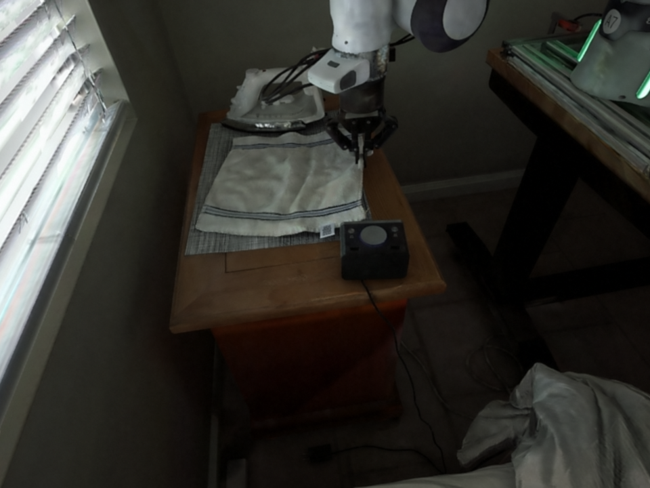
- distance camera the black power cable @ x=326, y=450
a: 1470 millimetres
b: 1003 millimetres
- b
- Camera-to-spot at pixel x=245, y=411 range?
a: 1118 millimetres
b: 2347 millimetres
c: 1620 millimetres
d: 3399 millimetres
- a
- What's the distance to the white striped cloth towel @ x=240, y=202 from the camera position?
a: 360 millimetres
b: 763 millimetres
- b
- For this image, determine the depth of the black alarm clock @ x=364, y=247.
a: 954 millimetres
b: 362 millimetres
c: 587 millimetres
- c
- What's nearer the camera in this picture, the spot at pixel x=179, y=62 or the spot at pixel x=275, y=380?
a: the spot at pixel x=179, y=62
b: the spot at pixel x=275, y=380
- b
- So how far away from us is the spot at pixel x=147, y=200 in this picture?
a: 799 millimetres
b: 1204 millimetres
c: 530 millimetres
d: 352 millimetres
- a
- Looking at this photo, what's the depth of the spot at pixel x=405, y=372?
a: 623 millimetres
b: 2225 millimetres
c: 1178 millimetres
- c
